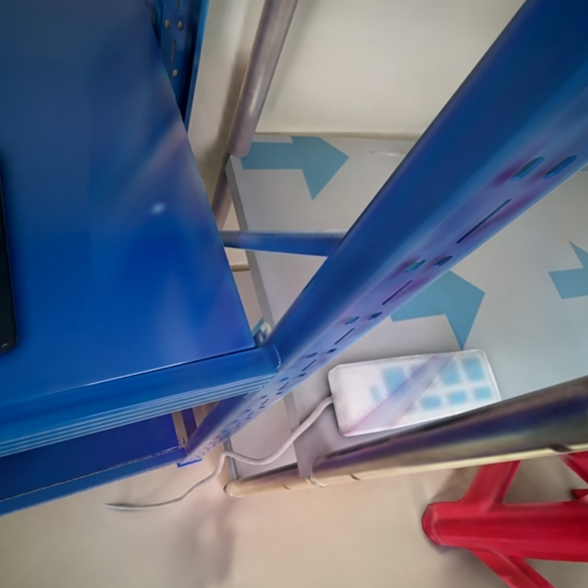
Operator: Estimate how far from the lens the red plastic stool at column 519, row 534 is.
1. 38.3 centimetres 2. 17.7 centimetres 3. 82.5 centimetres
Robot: 3
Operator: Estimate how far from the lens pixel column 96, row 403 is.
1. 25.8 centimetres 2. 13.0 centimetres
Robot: 1
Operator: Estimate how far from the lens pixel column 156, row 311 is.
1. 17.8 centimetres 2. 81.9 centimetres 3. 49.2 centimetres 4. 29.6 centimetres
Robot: 4
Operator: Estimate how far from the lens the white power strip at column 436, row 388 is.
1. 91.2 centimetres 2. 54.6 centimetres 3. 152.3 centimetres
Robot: 2
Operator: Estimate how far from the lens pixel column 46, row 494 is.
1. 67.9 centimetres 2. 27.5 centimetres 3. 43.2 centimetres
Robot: 1
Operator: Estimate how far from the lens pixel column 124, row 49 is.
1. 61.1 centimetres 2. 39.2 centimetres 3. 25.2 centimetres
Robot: 2
